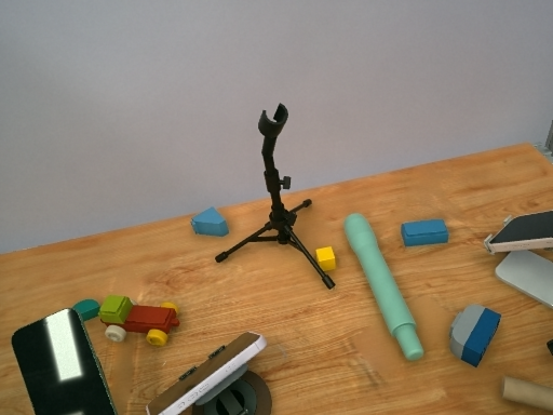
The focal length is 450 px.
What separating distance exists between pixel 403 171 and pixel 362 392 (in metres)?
0.429

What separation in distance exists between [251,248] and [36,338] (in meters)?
0.345

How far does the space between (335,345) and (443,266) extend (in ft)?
0.662

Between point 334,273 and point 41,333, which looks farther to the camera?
point 334,273

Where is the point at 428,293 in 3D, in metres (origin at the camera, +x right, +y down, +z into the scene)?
(0.210, 0.119, 0.616)

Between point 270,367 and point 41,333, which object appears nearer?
point 41,333

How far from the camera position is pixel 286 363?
56.9cm

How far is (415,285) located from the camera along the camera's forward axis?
0.629m

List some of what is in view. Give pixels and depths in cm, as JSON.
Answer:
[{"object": "black phone", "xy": [59, 342], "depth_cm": 46.8}, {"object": "black tripod", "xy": [278, 215], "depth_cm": 65.6}, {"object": "mint green tube", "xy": [395, 309], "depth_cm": 56.5}]

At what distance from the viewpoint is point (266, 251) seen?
72.0 cm

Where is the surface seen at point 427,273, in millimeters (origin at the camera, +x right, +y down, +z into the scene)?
(216, 95, 641)

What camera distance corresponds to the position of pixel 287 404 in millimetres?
530

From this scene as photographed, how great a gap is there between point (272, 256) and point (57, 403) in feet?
1.170

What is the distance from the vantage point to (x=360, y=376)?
0.542 m

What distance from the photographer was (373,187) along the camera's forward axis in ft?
2.618

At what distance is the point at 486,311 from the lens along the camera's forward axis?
547mm

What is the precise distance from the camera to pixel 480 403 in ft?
1.637

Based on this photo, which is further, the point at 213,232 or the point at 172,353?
the point at 213,232
